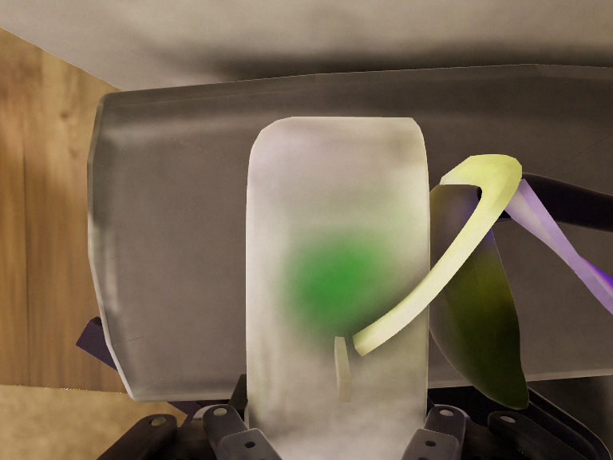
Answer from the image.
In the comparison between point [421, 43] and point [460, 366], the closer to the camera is point [460, 366].
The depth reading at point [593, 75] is 245 mm.
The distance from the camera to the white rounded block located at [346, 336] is 132 mm.
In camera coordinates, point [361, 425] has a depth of 135 mm.
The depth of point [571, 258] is 102 mm.
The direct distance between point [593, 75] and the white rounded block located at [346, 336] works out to 248 mm.
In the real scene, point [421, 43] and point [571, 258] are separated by 207 mm, point to point.
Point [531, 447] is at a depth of 109 mm.
